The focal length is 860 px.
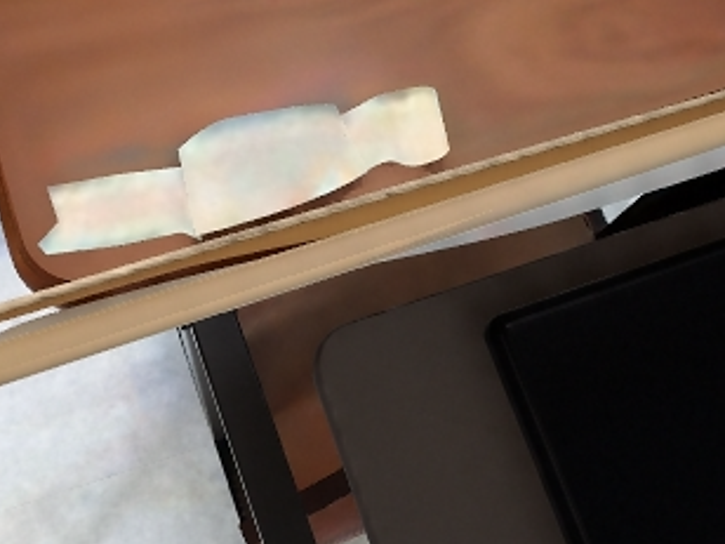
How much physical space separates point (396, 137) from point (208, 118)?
5.4cm

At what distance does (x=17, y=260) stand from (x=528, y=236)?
32.92 inches

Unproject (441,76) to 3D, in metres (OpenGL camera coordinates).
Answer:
(0.024, 0.060, -0.261)

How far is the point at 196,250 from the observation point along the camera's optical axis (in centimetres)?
8.6

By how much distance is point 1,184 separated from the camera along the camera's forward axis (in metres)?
0.234

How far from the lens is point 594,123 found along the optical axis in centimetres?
26.4

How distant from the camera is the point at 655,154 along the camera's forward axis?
0.278 feet

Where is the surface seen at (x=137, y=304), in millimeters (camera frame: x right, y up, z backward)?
(-19, -3, -74)

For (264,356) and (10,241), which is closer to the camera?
(10,241)

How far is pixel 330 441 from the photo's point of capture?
0.911 meters

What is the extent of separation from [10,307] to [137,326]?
0.053ft

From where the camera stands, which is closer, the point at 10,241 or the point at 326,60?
the point at 10,241

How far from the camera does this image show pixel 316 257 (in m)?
0.077

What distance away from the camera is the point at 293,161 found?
0.790 feet

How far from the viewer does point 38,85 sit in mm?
241

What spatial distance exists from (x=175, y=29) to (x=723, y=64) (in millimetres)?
178

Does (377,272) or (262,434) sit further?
(377,272)
